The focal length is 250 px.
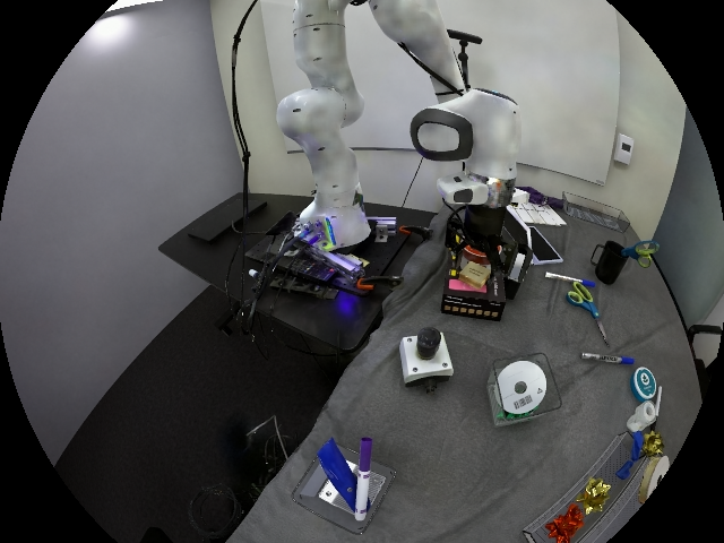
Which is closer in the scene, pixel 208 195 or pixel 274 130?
pixel 274 130

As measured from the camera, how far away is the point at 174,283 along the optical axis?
1.57 meters

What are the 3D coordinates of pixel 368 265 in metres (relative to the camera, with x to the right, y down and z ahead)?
(0.016, -0.016, 0.641)

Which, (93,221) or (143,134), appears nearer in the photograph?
(93,221)

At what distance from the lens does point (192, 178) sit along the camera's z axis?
4.915 feet

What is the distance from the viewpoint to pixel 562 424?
0.27 meters

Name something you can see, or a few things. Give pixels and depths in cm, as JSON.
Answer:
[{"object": "black flat slab", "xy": [215, 227], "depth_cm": 95.0}, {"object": "purple marker", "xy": [361, 507], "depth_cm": 22.1}, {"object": "tan stamp block", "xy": [474, 275], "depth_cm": 46.9}, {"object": "empty clear divided tray", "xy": [601, 216], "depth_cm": 67.1}, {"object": "emergency stop box", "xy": [429, 362], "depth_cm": 36.9}]

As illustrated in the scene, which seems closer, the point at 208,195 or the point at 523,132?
the point at 523,132

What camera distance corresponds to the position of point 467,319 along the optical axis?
488 millimetres

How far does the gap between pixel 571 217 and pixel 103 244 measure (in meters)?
2.52

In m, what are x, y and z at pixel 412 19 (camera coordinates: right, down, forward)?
(0.074, -0.370, 0.232)

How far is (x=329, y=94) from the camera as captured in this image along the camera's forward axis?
0.41 m

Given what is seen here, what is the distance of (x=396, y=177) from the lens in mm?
1282

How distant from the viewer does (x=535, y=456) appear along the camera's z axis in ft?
0.82

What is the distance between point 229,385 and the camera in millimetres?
1159

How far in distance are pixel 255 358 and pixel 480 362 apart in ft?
4.13

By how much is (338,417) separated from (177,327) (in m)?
1.80

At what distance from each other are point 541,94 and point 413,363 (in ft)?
3.67
